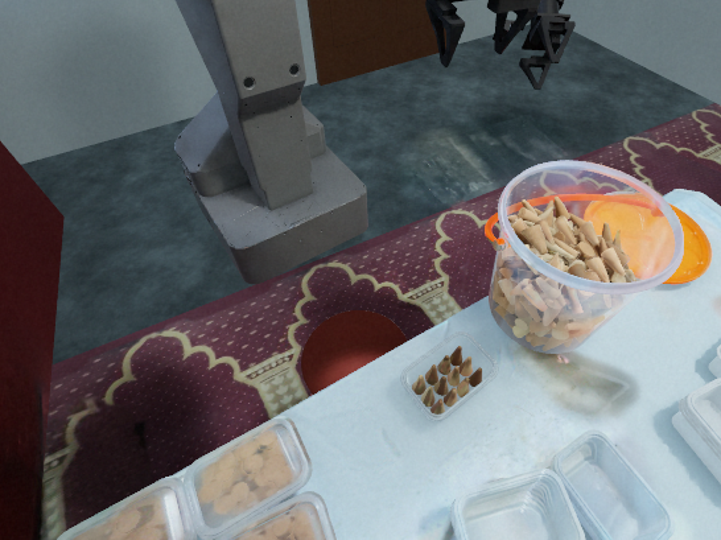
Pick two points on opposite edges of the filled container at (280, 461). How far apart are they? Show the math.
True size ~ 7.9 cm
Edges: (226, 443), (263, 512)
Size in pixels = sqrt((263 - 226)**2 + (512 - 443)**2) = 78 px
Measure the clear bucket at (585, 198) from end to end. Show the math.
True size ~ 25.0 cm
Edges: (489, 306), (646, 185)
Size in pixels = sqrt((646 - 489)**2 + (306 - 185)**2) = 198 px
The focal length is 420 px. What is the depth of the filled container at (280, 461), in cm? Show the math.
Distance = focal length * true size / size in pixels = 420 * 7.9 / 78 = 42.5 cm
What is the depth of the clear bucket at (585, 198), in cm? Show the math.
Distance = focal length * true size / size in pixels = 420 * 25.0 / 198 = 53.0 cm
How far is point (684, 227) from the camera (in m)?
0.726
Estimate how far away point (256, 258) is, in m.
1.330
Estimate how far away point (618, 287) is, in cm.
41.6
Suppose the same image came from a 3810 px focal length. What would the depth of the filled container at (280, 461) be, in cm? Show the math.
Distance = focal length * true size / size in pixels = 3810 * 7.9 / 78 = 385.9 cm
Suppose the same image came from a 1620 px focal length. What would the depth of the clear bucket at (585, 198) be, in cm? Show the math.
Distance = focal length * true size / size in pixels = 1620 * 25.0 / 198 = 204.5 cm
